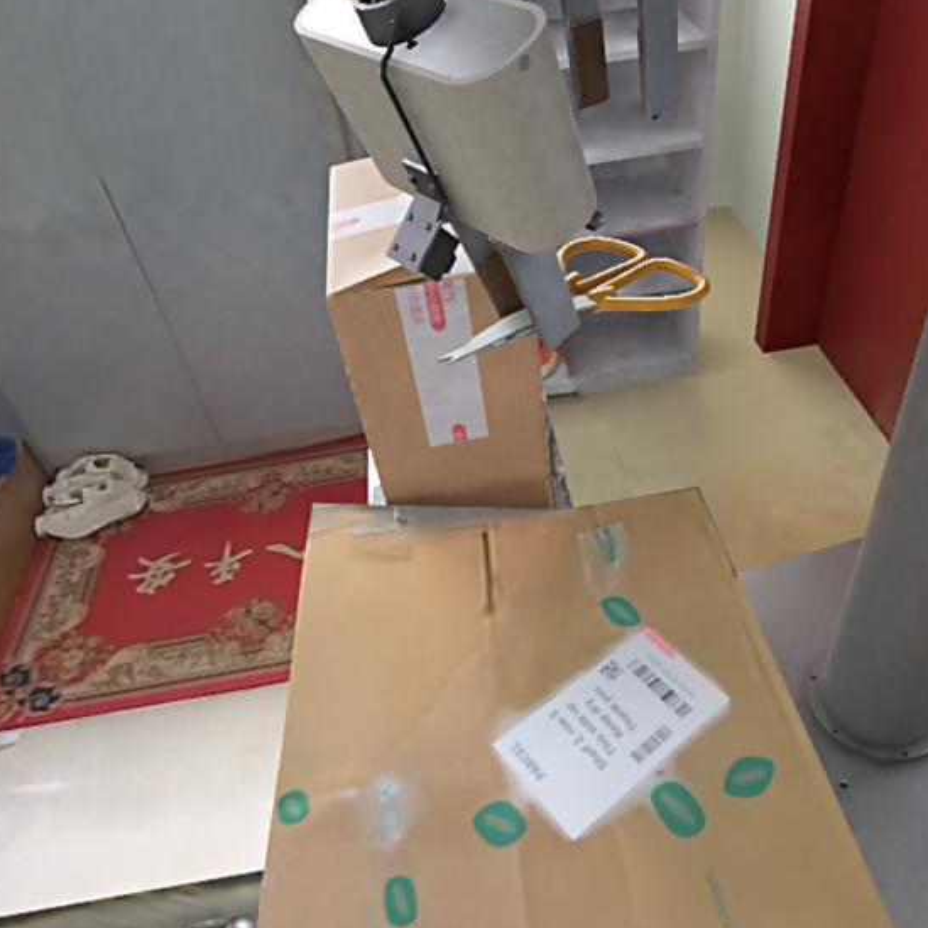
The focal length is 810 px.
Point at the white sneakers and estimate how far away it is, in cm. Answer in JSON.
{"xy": [105, 485], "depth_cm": 207.2}
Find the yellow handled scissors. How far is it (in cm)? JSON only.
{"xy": [607, 293], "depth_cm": 48.9}
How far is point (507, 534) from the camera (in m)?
0.643
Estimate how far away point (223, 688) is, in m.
1.715
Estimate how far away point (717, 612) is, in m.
0.571
